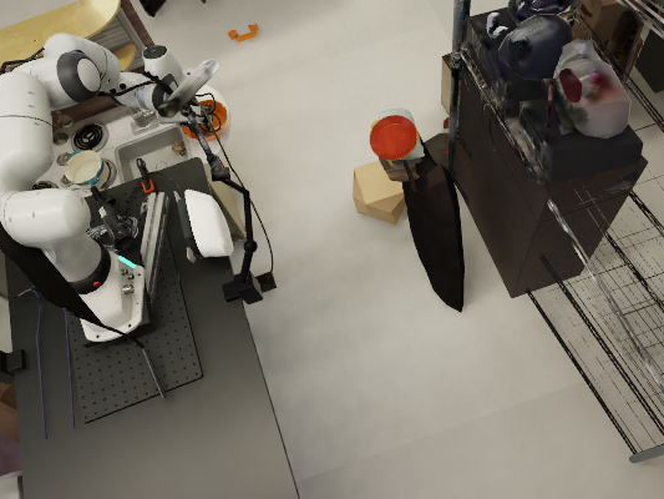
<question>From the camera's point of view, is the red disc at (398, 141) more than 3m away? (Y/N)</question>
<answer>N.</answer>
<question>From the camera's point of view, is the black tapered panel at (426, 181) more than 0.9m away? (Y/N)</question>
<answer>Y.</answer>
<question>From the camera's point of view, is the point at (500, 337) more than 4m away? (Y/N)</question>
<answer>N.</answer>
